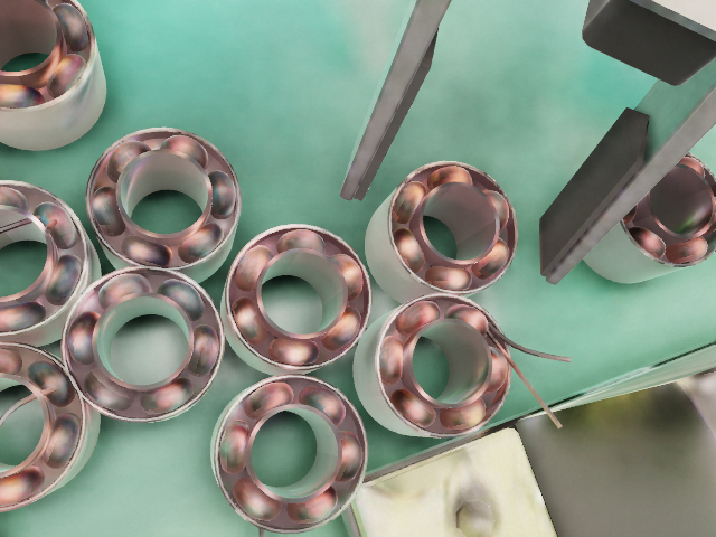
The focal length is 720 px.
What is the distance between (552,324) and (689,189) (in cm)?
6.9

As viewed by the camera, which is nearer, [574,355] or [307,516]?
[307,516]

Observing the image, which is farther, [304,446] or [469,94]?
[469,94]

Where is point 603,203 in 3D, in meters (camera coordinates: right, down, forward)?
(0.071, -0.019, 0.210)

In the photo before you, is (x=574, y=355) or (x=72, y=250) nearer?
(x=72, y=250)

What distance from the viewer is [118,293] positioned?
0.206 m

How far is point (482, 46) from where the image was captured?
290 mm

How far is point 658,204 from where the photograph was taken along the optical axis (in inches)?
11.03

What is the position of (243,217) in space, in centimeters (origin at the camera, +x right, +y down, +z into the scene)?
(-4.0, -1.8, 25.4)

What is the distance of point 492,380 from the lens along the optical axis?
22.7 centimetres

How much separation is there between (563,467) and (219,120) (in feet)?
0.548

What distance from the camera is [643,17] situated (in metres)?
0.132

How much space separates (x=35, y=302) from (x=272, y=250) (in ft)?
0.229

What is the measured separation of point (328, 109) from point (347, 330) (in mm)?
94

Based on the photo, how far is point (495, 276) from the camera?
237mm

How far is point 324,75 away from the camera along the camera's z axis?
0.272 metres

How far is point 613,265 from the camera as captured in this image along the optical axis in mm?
268
